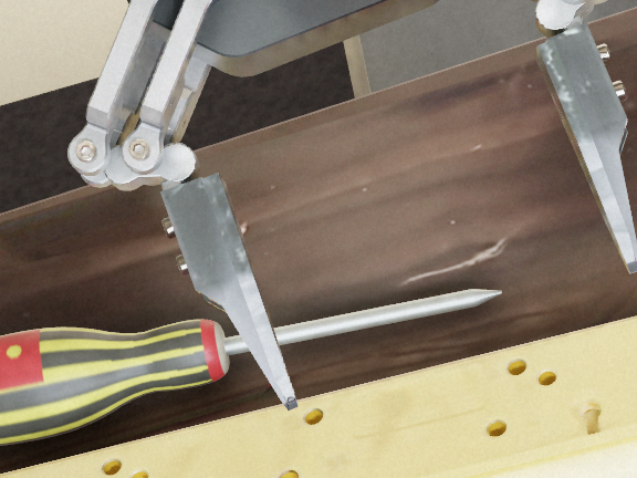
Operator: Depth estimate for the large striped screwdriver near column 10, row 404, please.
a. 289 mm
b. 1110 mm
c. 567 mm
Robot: b
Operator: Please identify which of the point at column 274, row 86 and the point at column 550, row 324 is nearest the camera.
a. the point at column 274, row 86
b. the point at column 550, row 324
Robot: b
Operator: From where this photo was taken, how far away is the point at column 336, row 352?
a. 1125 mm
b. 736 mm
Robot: a
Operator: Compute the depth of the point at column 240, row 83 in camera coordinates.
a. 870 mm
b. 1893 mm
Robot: b
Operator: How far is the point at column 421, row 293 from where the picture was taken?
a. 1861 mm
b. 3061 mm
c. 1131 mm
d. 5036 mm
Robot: c
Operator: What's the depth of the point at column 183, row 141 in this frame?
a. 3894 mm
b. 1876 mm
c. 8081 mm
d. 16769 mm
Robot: b
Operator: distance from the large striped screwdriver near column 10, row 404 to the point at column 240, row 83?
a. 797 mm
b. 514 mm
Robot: a
